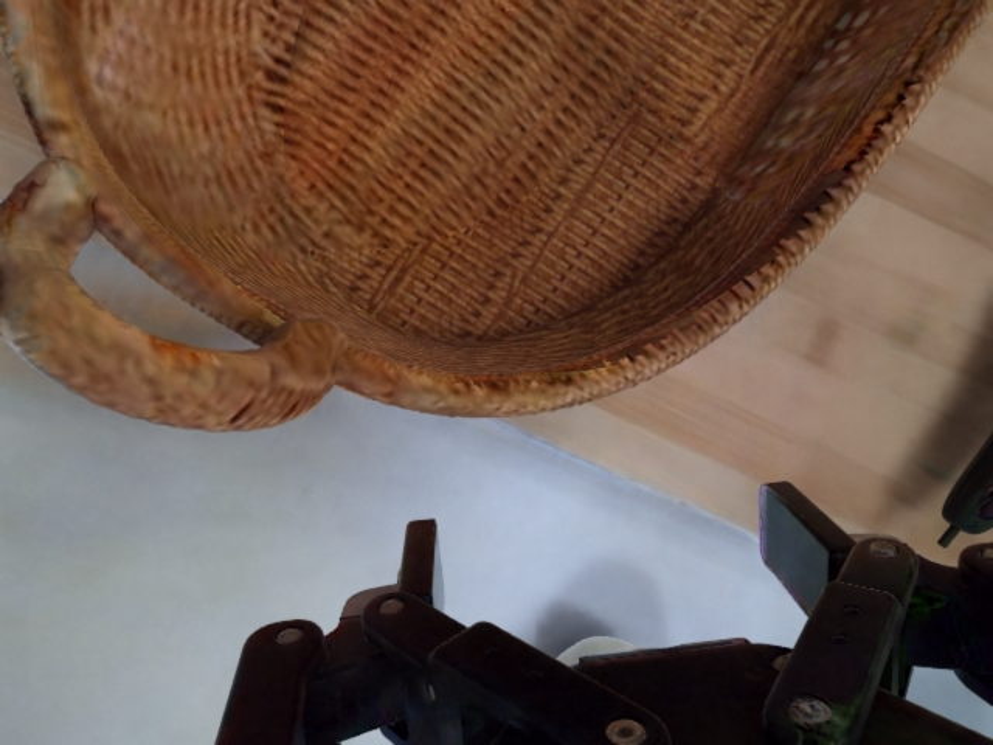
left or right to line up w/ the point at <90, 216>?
Left.

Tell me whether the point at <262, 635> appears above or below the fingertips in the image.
Below.

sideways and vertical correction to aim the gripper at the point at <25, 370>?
Left: 21.2 cm; up: 1.2 cm.

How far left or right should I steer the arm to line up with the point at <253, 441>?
Left: 12.1 cm.

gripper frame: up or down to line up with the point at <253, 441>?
Down.

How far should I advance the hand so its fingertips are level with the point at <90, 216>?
4.6 cm.

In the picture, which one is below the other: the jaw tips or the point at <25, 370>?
The jaw tips.

